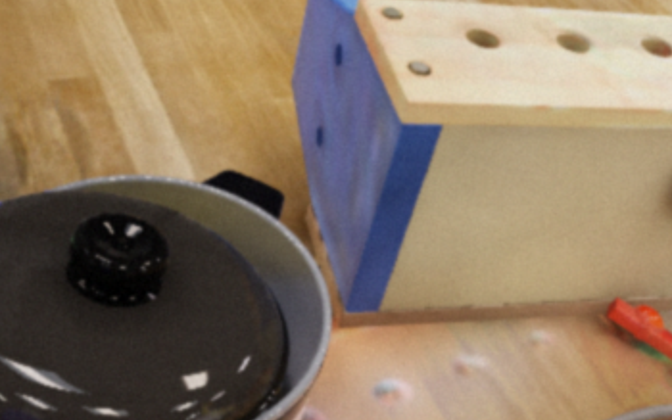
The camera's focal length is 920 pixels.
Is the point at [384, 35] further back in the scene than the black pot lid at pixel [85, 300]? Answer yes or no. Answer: Yes.
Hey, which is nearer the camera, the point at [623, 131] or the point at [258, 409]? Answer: The point at [258, 409].
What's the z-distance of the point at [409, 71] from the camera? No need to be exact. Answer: 13 inches.
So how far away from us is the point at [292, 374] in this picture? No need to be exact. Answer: 14 inches.
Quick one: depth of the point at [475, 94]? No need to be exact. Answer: 13 inches.
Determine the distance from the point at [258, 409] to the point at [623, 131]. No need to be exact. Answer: 7 inches.
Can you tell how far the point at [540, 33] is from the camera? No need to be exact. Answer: 15 inches.
